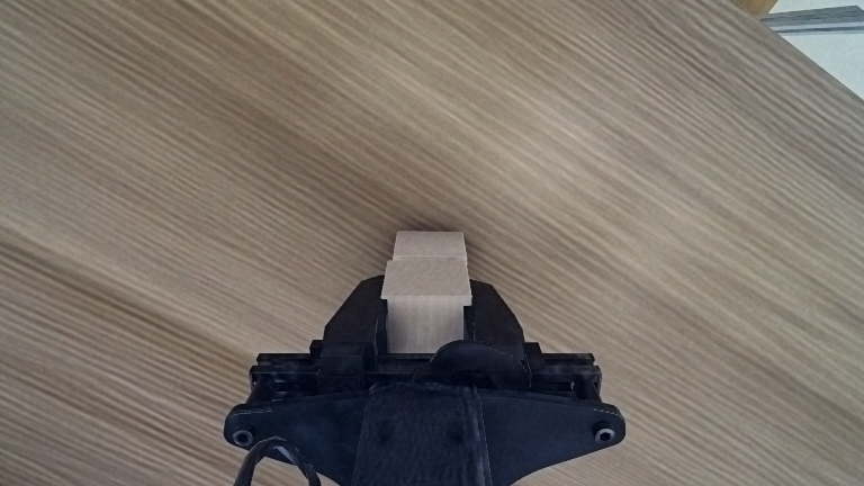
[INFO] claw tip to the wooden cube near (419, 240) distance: 32 millimeters
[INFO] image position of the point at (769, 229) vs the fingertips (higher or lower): higher
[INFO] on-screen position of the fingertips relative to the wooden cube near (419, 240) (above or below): below
